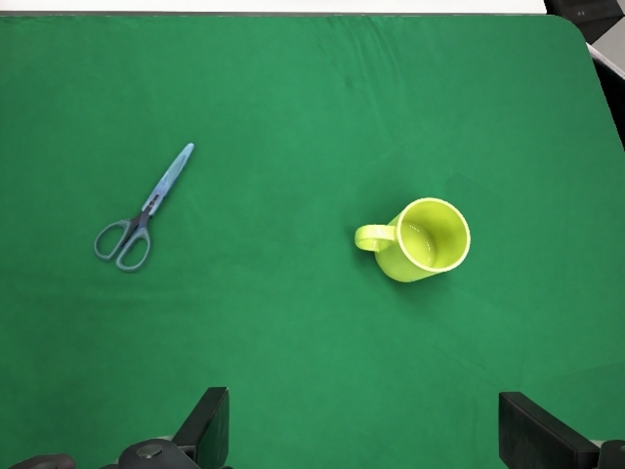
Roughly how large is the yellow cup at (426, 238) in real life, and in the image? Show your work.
Physical span ≈ 12.1 cm
Edge pixels: (377, 262), (464, 220)
Span in pixels = √((464 - 377)² + (262 - 220)²) = 97 px
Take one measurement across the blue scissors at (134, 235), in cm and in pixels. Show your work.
Physical span ≈ 5.6 cm
Edge pixels: (124, 219), (148, 257)
Span in pixels = √((148 - 124)² + (257 - 219)²) = 45 px
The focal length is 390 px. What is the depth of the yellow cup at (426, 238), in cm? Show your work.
Depth = focal length · physical span / span in pixels = 390 · 12.1 / 97 = 48.6 cm
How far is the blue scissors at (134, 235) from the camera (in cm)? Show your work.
Depth = focal length · physical span / span in pixels = 390 · 5.6 / 45 = 48.5 cm
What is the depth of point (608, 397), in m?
0.513
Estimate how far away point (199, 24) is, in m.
0.569
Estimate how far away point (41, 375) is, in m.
0.425
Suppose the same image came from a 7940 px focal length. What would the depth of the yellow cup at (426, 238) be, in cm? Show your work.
Depth = focal length · physical span / span in pixels = 7940 · 12.1 / 97 = 990.5 cm
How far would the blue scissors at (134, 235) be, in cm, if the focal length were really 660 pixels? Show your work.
Depth = focal length · physical span / span in pixels = 660 · 5.6 / 45 = 82.1 cm
